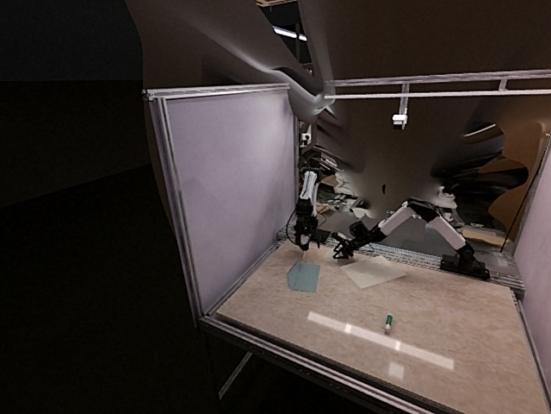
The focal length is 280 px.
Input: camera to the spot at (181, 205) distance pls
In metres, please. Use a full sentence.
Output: Measured from the camera, the spot at (181, 205) is 1.0 m away.
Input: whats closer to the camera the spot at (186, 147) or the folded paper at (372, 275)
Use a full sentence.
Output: Of the spot at (186, 147) and the folded paper at (372, 275), the lower depth value goes to the spot at (186, 147).
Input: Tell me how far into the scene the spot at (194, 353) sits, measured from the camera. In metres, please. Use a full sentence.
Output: Looking through the camera, the spot at (194, 353) is about 1.9 m away.
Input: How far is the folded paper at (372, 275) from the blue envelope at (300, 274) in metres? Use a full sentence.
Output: A string stretched from the folded paper at (372, 275) to the blue envelope at (300, 274) would measure 0.3 m.
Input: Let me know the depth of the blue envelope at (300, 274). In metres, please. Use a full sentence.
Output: The blue envelope at (300, 274) has a depth from the camera of 1.4 m.
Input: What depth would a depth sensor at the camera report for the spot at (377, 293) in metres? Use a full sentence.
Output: In this image, the depth of the spot at (377, 293) is roughly 1.3 m.
